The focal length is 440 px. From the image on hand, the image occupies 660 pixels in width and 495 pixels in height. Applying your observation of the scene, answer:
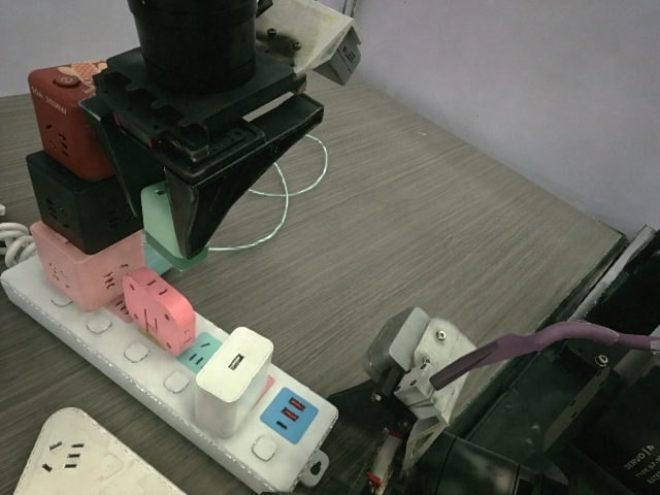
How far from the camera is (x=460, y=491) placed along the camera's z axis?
239 mm

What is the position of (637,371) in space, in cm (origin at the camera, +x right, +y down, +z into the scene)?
(14.5, 5.9, 20.9)

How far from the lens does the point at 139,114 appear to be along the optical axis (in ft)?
0.700

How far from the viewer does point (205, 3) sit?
187 mm

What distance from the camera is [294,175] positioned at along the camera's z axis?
2.058 ft

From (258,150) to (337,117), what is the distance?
1.931 ft

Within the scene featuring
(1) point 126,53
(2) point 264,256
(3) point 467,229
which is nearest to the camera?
(1) point 126,53

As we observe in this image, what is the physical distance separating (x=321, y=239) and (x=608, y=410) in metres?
0.371

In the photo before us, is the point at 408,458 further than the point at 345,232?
No

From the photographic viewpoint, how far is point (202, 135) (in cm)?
20.7

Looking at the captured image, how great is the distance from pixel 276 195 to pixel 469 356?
0.431 metres

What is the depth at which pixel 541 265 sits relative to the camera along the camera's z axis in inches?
23.39

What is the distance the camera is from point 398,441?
24.1 cm

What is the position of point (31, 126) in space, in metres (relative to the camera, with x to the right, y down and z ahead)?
(-0.394, -0.160, 0.584)

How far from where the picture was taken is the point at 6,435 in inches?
12.35

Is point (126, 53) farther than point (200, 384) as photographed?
No

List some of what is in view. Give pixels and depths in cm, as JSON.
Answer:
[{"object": "long white power strip", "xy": [262, 440], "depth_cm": 31.6}, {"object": "pink plug adapter", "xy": [64, 262], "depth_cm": 33.4}, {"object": "flat pink adapter", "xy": [152, 314], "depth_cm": 33.6}, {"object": "white usb charger", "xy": [222, 413], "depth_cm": 28.7}]

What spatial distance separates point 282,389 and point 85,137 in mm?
227
